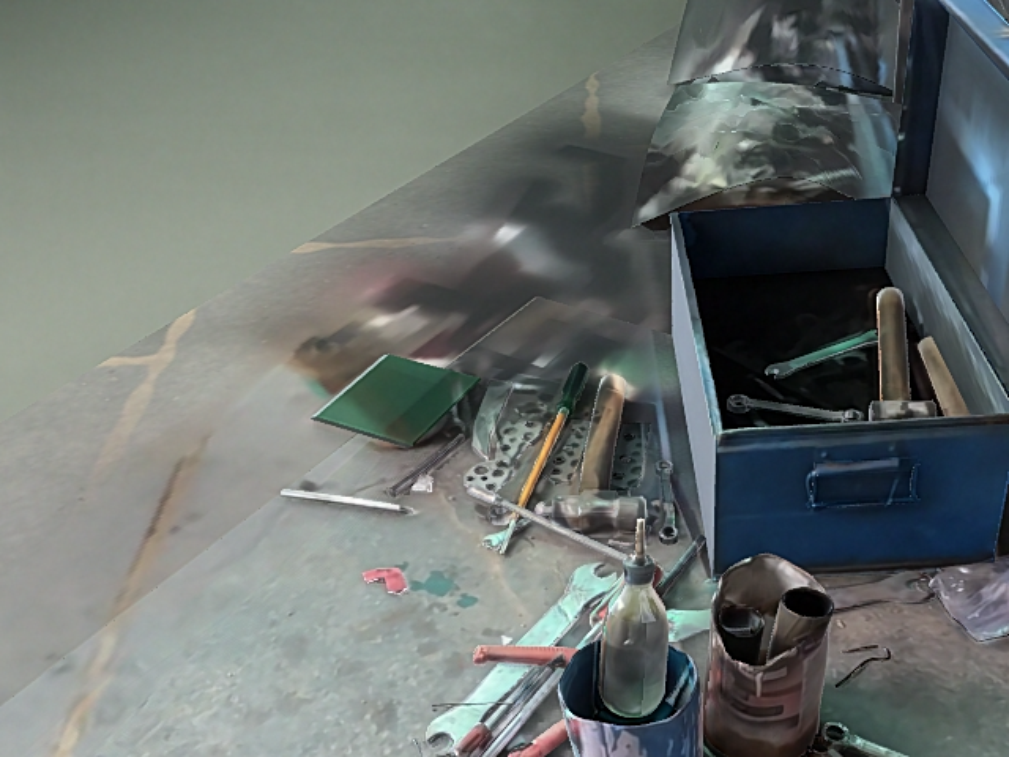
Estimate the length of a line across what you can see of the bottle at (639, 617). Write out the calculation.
Actual span ≈ 4.9 cm
Edge pixels: (604, 615), (668, 620)
Apparent span = sqrt((668 - 604)^2 + (620 - 615)^2) = 64 px
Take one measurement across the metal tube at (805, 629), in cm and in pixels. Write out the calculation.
Actual span ≈ 3.9 cm
Edge pixels: (775, 622), (826, 635)
Apparent span = sqrt((826 - 775)^2 + (635 - 622)^2) = 53 px
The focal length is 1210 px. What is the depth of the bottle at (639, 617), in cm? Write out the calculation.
Distance from the camera = focal length * actual span / apparent span = 1210 * 4.9 / 64 = 92.6 cm
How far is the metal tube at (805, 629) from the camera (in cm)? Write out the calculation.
Distance from the camera = focal length * actual span / apparent span = 1210 * 3.9 / 53 = 89.0 cm
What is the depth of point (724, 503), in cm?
113.1
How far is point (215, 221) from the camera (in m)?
1.985
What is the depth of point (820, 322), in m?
1.407
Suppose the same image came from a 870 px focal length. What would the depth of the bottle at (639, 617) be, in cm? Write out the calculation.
Distance from the camera = focal length * actual span / apparent span = 870 * 4.9 / 64 = 66.6 cm
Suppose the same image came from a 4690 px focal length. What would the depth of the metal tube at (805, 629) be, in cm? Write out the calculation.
Distance from the camera = focal length * actual span / apparent span = 4690 * 3.9 / 53 = 345.1 cm
